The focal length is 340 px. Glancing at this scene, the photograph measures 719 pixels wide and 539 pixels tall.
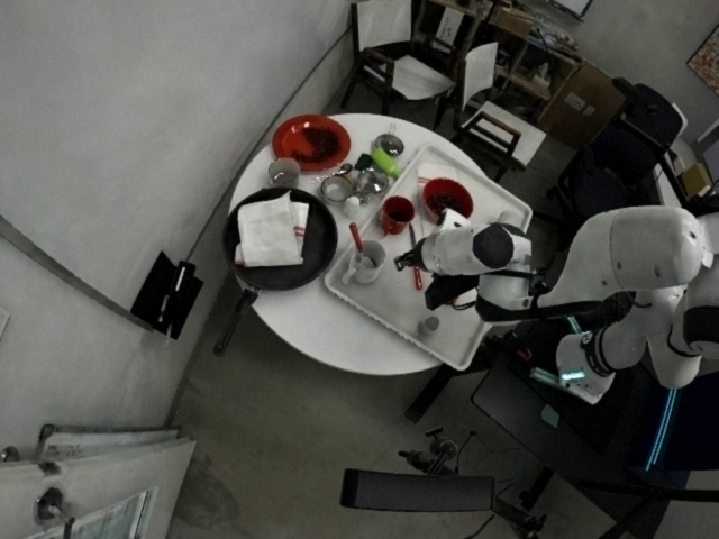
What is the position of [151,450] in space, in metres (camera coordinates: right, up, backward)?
(-0.672, -0.585, -0.862)

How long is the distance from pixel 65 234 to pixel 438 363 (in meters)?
0.915

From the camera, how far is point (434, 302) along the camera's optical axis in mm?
669

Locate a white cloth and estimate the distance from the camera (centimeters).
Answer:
[281,225], 85.9 centimeters

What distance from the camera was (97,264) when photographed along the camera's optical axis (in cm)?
60.7

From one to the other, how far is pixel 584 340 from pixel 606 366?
9.3 cm

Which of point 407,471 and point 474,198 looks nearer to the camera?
point 474,198

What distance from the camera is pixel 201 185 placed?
38.30 inches

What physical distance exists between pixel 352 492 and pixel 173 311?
2.956ft

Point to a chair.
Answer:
(504, 135)

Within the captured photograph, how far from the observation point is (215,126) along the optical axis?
903 mm

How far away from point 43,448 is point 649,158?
281.9 centimetres

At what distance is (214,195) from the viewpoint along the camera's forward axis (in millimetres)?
1083

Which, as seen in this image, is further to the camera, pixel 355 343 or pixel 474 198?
pixel 474 198

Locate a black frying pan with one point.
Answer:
[280,280]

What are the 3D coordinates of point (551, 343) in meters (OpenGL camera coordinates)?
(0.543, -0.209, -0.859)

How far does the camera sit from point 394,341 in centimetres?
87.9

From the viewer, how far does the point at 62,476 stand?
422 mm

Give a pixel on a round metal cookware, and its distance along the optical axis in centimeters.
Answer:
[391, 148], 108.8 centimeters

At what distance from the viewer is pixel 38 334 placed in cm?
46.5

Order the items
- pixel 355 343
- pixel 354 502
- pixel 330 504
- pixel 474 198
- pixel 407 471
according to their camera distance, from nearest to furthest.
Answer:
pixel 354 502, pixel 355 343, pixel 474 198, pixel 330 504, pixel 407 471
